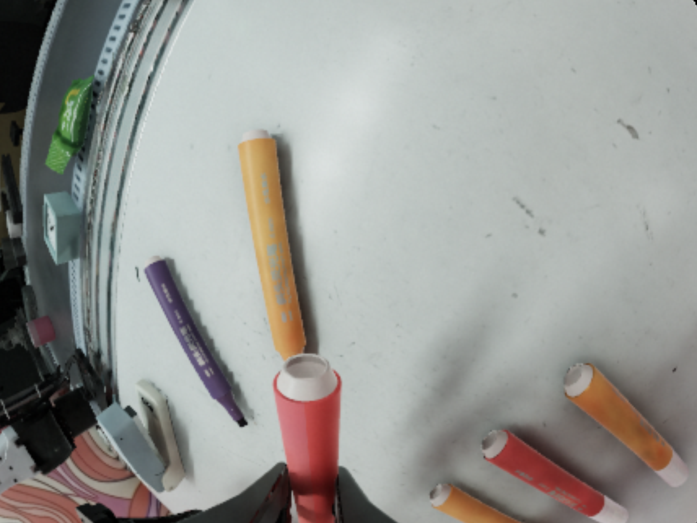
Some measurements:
the pinkish-red pen at column 315, row 473 distance from the green snack bag at column 69, row 118 (mm): 320
front-most of the stapler at column 119, row 426, the orange pen at column 261, row 150: orange pen
nearer item, the pinkish-red pen at column 315, row 473 vs the spot at pixel column 517, row 259: pinkish-red pen at column 315, row 473
